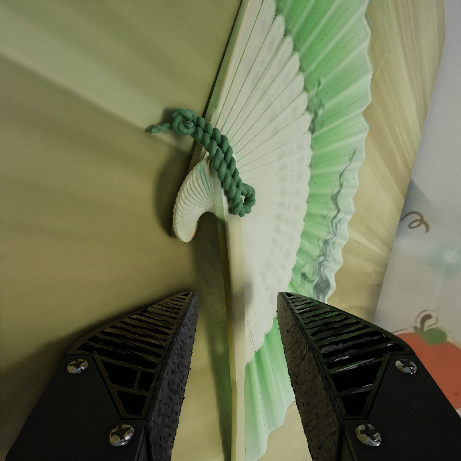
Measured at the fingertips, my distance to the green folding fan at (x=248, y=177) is 1.9 inches.
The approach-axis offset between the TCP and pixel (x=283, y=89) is 1.6 inches.
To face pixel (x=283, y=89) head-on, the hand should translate 0.8 inches to the right and 3.1 inches up.
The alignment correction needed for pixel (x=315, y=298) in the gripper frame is 2.1 inches to the right and 1.9 inches down.
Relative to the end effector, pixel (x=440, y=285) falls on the right.
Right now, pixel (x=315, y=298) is 4.4 inches from the gripper tips.
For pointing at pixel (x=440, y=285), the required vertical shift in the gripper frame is down.
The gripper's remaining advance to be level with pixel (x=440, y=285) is 10.3 inches.
